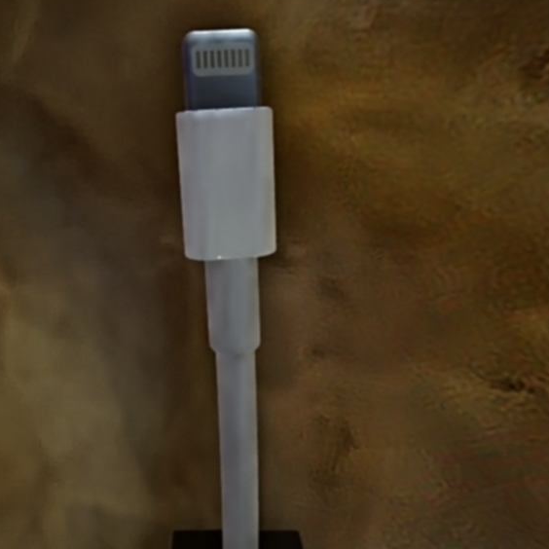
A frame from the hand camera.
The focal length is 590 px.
<question>Estimate how far from the lens pixel (78, 33) is. (Unit: centimeters)</question>
<answer>7.5 cm.</answer>
<question>Okay, the white adapter @ (229, 147) versus pixel (13, 518): which one's closer to the camera?</question>
<answer>The white adapter @ (229, 147).</answer>
<question>which one is more distant pixel (436, 68) or pixel (24, 340)</question>
<answer>Pixel (24, 340).</answer>
<question>What distance separates pixel (233, 6) from the camera? (Unit: centimeters)</question>
<answer>6.8 cm.</answer>
<question>Depth to pixel (469, 499), please. (Unit: centimeters)</question>
<answer>7.8 cm.</answer>
<question>How far is pixel (233, 6) from the white adapter @ (229, 147)? (Unit: centimeters)</question>
<answer>2.6 cm.</answer>
